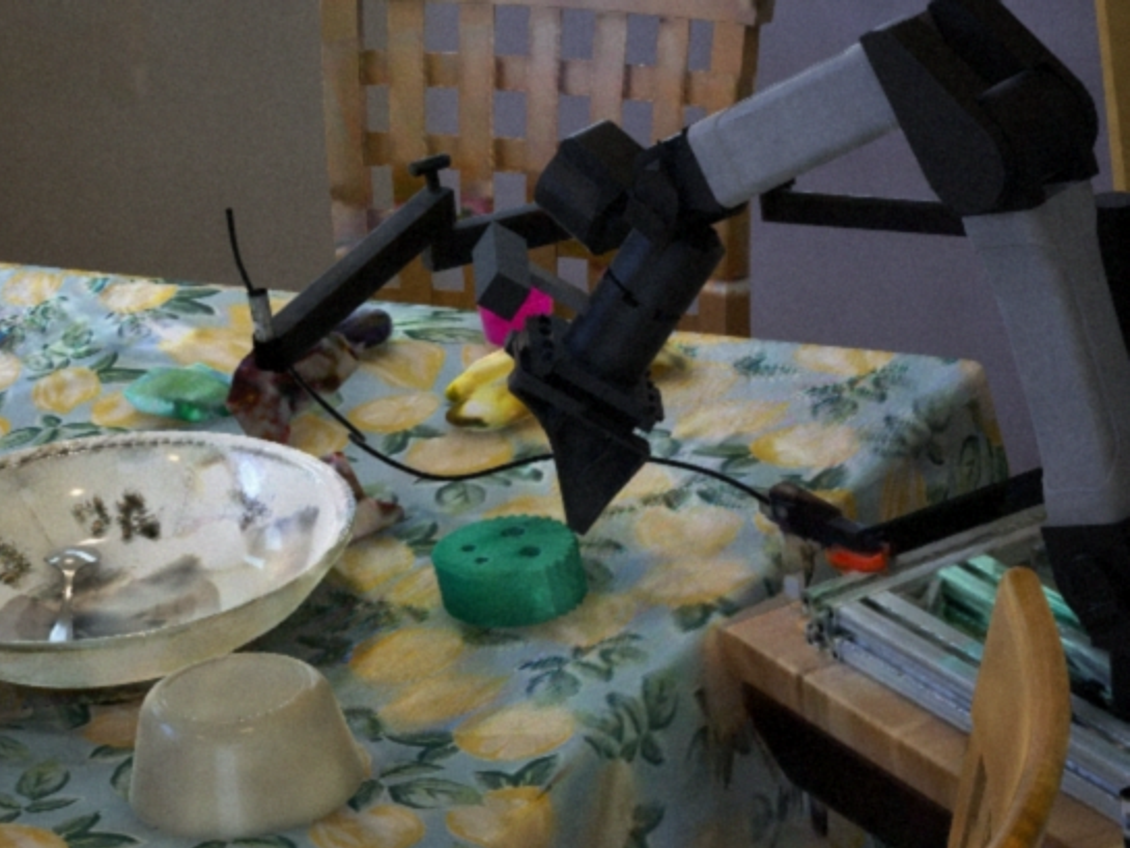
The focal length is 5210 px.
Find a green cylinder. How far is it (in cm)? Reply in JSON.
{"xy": [533, 581], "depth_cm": 335.0}
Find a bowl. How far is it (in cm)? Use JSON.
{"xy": [272, 741], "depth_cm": 312.6}
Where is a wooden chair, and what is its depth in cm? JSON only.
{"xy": [1021, 664], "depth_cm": 280.8}
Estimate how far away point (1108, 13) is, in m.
4.420
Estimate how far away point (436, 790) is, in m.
3.162
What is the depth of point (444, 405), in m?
3.715
